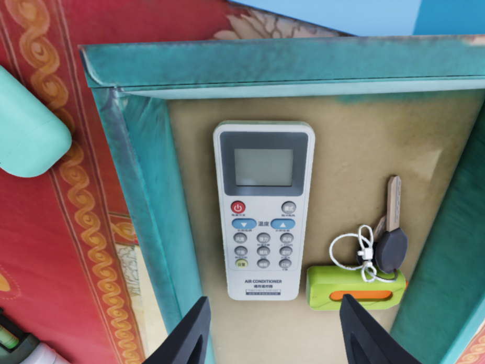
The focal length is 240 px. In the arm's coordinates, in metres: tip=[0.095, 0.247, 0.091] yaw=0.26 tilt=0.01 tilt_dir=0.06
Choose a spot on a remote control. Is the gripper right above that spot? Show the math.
Remote control: pixel (275, 225)
Where the gripper would land: (272, 236)
Offset right in the image ≈ 0.002 m
Offset up in the image ≈ 0.010 m
Image right, in the arm's axes = (cos(yaw), sin(yaw)) = (cos(0.26), sin(0.26)) = (0.966, 0.257)
Image up, in the arm's axes = (-sin(yaw), cos(yaw)) = (-0.257, 0.966)
Move = offset right × image right + offset up × image up = 0.002 × (0.966, 0.257) + 0.010 × (-0.257, 0.966) = (-0.001, 0.010) m
Goal = tip + move = (0.095, 0.247) + (-0.001, 0.010) = (0.094, 0.257) m
Length of the move = √((-0.001)² + 0.010²) = 0.010 m
Lined up (within 0.02 m)? 0.010 < 0.02, so yes
